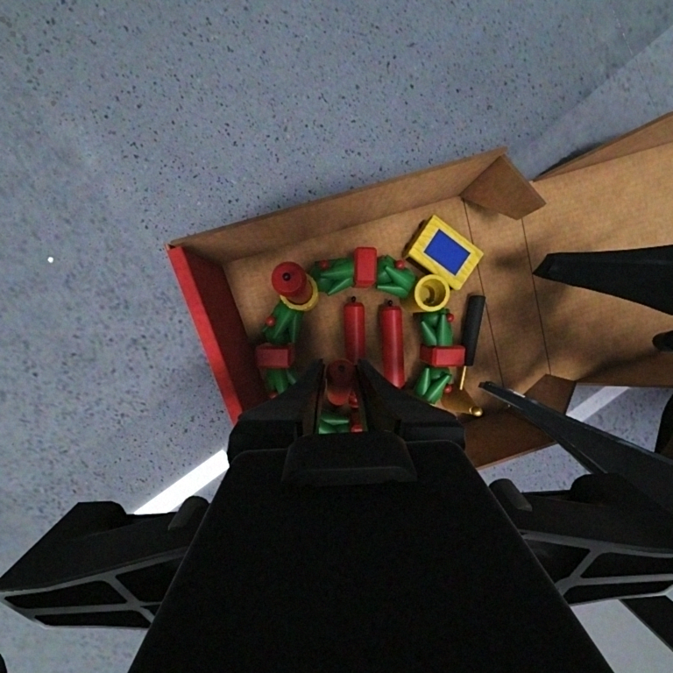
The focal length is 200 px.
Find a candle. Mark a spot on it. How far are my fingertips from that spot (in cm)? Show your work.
Where the fingertips would meet: pixel (339, 373), depth ≈ 12.3 cm
Candle: pixel (343, 380), depth ≈ 9.9 cm
Ahead = object depth - fingertip depth = 9.9 - 12.3 = -2.4 cm
Right of the fingertips ≈ 0.1 cm
Down from the fingertips ≈ 0.1 cm
Distance = √(ahead² + right² + down²) = √((-2.4)² + 0.1² + 0.1²) = 2.4 cm
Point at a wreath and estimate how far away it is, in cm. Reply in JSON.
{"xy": [276, 328], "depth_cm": 13.0}
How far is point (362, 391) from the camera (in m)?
0.098
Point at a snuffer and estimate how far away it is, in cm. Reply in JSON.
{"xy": [474, 318], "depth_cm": 15.2}
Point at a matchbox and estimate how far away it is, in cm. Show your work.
Pixel: (443, 249)
Edges: (416, 235), (470, 273)
Size in pixels = √((470 - 416)² + (273 - 235)²) = 66 px
Physical size ≈ 4.8 cm
Distance from the camera = focal length · physical size / size in pixels = 200 · 4.8 / 66 = 14.5 cm
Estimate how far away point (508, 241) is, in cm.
15.9
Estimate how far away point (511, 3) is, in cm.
14.5
